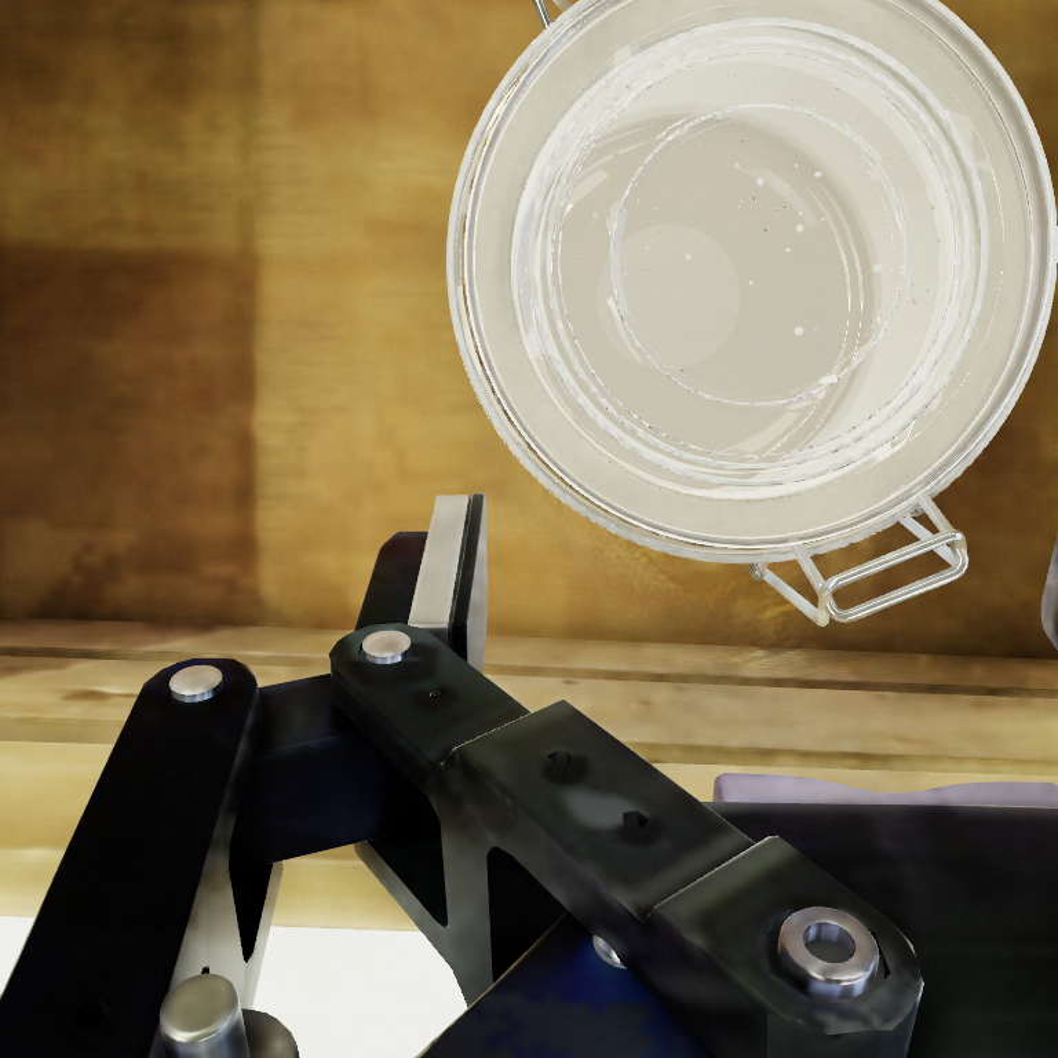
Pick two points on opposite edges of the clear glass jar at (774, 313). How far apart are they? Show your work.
True size ≈ 8.9 cm
Edge pixels: (450, 313), (1049, 313)
Apparent size = 1049 - 450 = 599 px
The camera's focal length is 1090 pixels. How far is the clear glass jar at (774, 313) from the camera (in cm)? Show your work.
Distance from the camera = focal length · true size / apparent size = 1090 · 8.9 / 599 = 16.2 cm
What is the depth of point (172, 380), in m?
0.265
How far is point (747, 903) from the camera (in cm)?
7.3
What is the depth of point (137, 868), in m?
0.088
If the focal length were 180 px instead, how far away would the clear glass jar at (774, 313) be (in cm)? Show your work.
Distance from the camera = focal length · true size / apparent size = 180 · 8.9 / 599 = 2.7 cm
